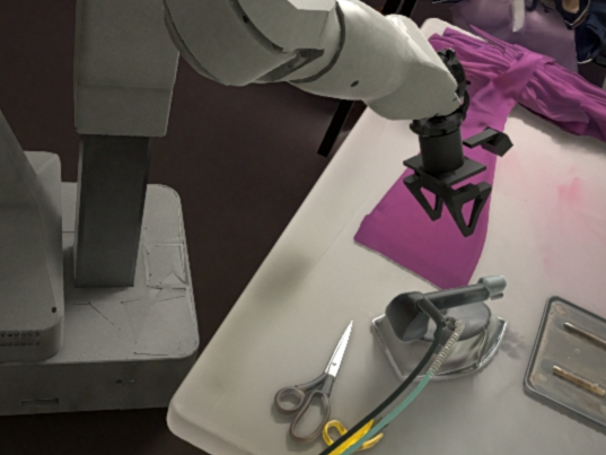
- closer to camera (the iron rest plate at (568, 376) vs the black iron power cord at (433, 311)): The black iron power cord
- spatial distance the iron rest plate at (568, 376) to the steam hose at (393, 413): 0.4 m
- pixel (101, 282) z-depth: 1.9 m
